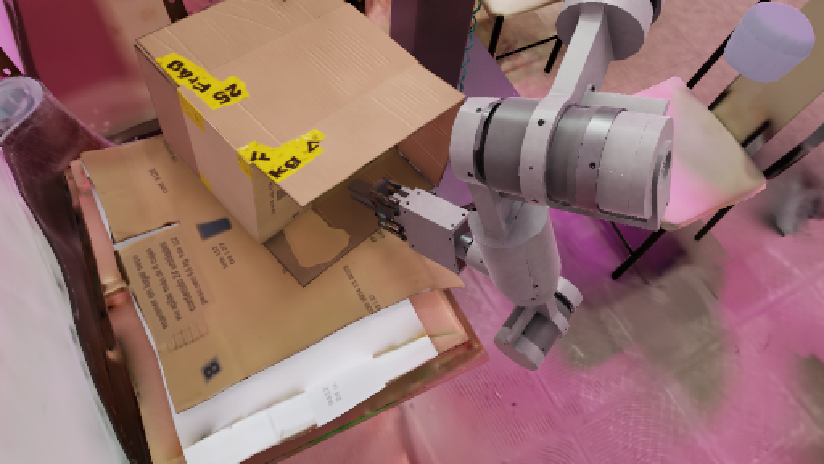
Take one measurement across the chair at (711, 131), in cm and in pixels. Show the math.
Real size ≈ 43.3 cm
Edges: (671, 77), (757, 193)
Size in pixels = √((757 - 671)² + (193 - 77)²) = 144 px
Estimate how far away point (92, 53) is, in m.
1.186
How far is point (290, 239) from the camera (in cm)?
86.0
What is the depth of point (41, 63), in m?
1.183
